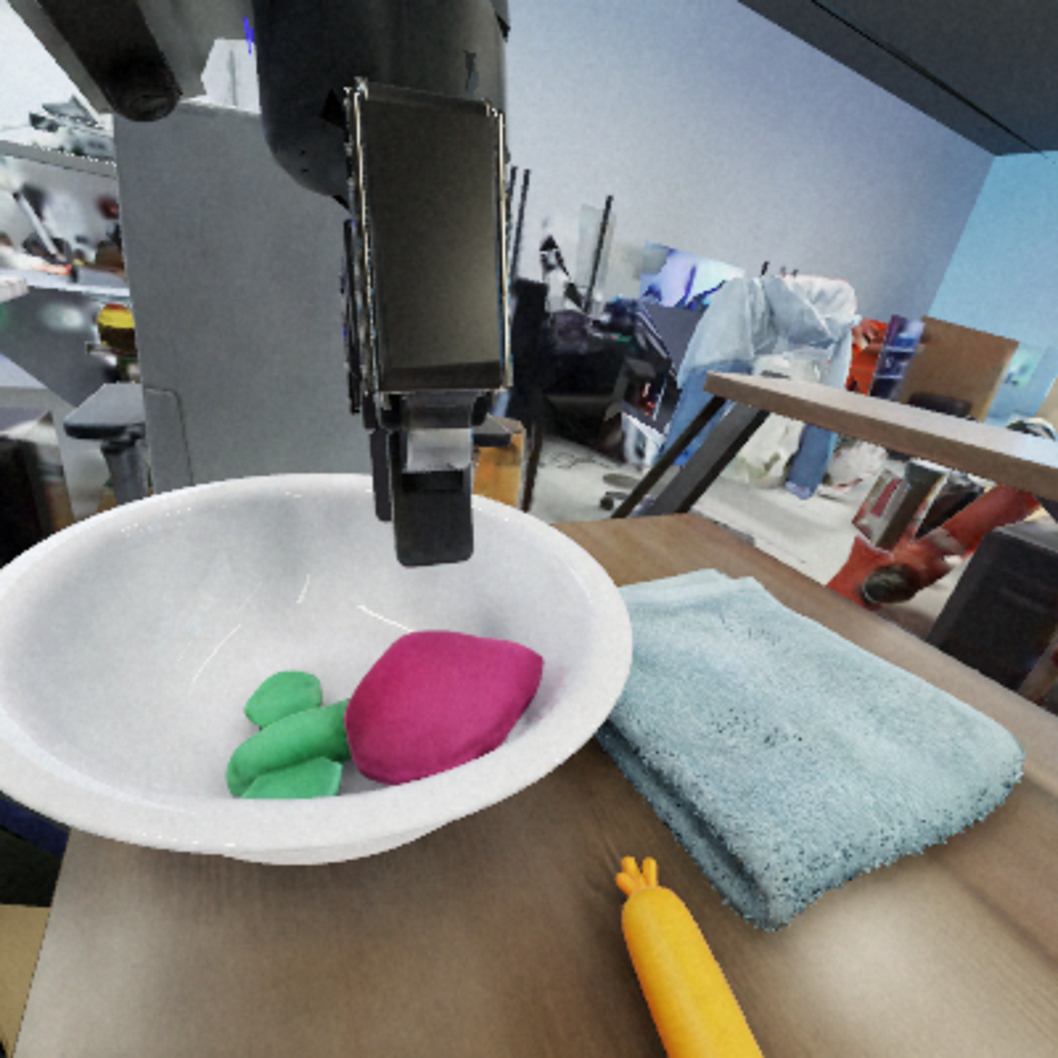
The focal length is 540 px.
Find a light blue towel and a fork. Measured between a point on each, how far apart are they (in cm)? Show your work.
Light blue towel: pixel (768, 728), depth ≈ 21.8 cm
Fork: pixel (657, 932), depth ≈ 14.7 cm
Offset in the image plane ≈ 7.2 cm
Depth offset = 21.8 - 14.7 = 7.1 cm
Straight-line distance = sqrt(offset in the image plane^2 + depth offset^2) = sqrt(7.2^2 + 7.1^2) = 10.1 cm
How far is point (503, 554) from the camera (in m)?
0.261
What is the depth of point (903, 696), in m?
0.251
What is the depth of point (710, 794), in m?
0.182
